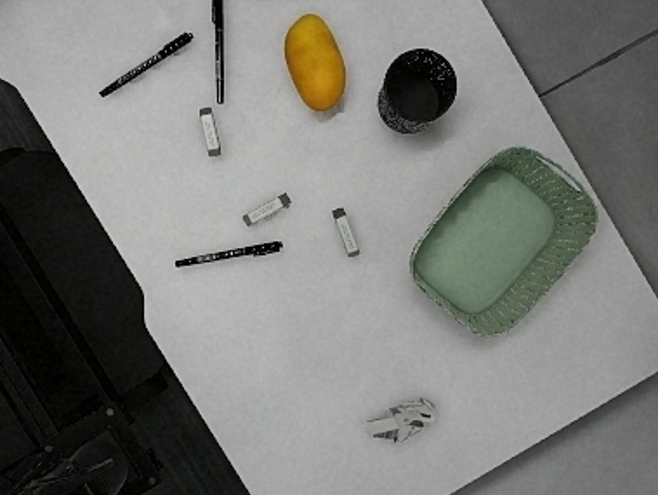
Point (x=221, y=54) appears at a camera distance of 835 mm.
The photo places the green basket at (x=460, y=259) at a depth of 855 mm.
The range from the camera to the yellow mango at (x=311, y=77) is 795 mm.
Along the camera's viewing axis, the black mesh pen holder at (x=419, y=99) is 848 mm out.
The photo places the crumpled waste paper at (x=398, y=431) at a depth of 846 mm.
